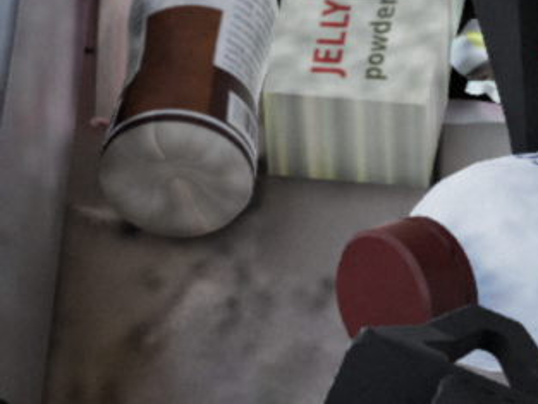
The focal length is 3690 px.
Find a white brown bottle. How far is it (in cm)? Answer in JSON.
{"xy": [189, 2], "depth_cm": 133.9}
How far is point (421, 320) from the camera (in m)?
0.918
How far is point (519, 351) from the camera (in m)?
0.861
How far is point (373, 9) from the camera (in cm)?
135.3
